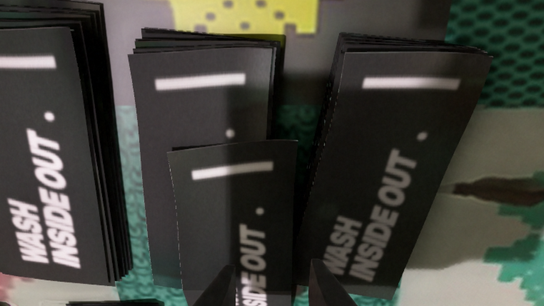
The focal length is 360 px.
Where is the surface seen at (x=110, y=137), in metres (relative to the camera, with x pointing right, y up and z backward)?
(-0.052, 0.005, -0.116)

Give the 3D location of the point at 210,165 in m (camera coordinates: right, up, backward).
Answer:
(-0.019, -0.004, -0.110)

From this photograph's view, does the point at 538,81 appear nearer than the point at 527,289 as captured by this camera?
Yes

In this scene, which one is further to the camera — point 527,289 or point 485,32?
point 527,289

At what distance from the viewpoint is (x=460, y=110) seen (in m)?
0.102

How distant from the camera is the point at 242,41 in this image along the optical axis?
9.9 centimetres

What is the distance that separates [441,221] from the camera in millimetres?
130

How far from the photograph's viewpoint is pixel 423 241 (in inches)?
5.26

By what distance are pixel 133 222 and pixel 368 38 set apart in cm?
10.2

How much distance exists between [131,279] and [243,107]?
9.1cm

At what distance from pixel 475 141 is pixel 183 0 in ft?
0.326

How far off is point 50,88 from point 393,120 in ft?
0.321

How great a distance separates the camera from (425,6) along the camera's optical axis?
100 millimetres

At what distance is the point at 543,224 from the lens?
129 millimetres

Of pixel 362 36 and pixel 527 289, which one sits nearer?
pixel 362 36

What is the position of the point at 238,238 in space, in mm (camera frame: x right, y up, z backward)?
(-11, -29, -122)

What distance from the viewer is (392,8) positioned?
100 millimetres

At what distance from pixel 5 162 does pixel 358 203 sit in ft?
0.366

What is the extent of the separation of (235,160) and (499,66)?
0.083 meters

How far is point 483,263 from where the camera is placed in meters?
0.137

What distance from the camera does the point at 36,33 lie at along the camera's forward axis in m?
0.096
